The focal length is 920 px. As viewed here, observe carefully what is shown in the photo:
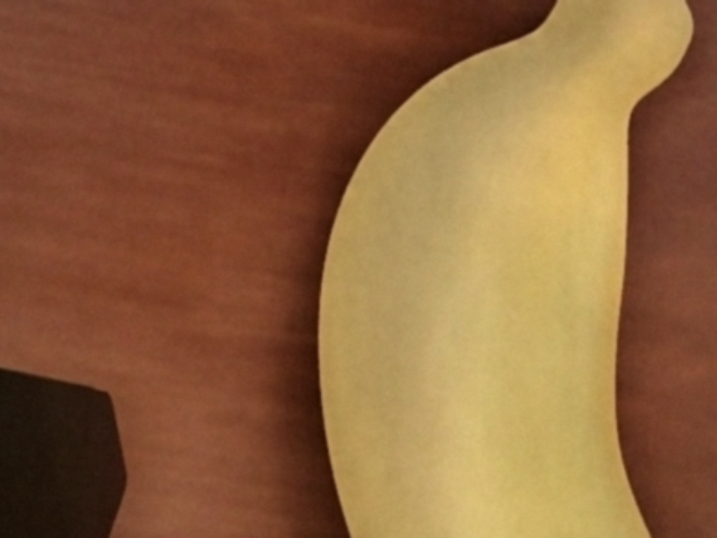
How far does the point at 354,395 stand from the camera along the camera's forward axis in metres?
0.093

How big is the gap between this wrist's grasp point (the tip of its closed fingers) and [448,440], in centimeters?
0.2

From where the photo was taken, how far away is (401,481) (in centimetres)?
9.0

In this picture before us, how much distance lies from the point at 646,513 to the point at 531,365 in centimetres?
3.7

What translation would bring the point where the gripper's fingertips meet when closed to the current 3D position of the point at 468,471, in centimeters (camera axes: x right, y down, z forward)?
(0.1, 0.4, 0.0)

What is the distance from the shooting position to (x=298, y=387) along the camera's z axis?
11.9cm

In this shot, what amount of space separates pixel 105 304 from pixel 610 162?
0.067 metres

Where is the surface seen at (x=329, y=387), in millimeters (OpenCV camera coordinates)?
(-3, 13, 97)

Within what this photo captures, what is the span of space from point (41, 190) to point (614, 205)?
0.076 m

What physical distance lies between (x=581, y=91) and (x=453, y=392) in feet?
0.121

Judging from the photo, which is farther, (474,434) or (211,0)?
(211,0)

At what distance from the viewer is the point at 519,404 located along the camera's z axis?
8.9cm

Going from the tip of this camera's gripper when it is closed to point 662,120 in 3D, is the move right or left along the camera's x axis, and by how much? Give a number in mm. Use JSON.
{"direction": "right", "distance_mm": 32}

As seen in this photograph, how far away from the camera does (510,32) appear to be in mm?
129

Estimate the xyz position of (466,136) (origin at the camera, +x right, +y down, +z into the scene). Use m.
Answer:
(0.011, -0.014, 0.095)

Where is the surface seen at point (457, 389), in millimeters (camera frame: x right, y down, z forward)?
(10, 12, 89)

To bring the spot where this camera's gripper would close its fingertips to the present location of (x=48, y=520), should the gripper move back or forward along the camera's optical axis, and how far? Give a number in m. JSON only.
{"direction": "back", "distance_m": 0.016}

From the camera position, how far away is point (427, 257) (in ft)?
0.301

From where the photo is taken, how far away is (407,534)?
90 mm

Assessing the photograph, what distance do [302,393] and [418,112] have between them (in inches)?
1.59

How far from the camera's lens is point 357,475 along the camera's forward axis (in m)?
0.093

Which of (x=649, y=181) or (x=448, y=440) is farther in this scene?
(x=649, y=181)

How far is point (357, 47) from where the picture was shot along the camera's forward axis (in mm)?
129

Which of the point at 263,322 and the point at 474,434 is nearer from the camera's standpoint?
the point at 474,434

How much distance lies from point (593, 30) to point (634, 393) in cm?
4.6
